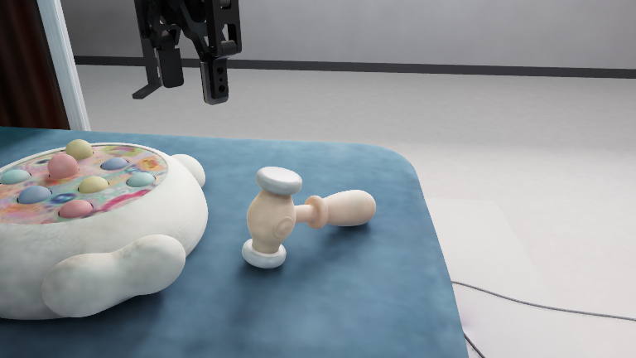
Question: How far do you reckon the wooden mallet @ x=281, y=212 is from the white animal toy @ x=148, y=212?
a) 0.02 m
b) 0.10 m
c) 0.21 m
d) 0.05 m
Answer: b)

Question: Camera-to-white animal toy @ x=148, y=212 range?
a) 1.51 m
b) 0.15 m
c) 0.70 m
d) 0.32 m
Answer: d)

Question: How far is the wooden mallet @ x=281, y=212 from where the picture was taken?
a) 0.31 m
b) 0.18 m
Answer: a)

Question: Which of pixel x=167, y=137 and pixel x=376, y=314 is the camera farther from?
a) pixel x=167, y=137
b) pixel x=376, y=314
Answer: a)

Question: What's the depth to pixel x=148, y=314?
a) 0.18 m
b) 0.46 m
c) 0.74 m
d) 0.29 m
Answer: d)

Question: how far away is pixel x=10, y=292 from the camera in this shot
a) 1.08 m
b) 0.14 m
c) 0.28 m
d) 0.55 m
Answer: c)

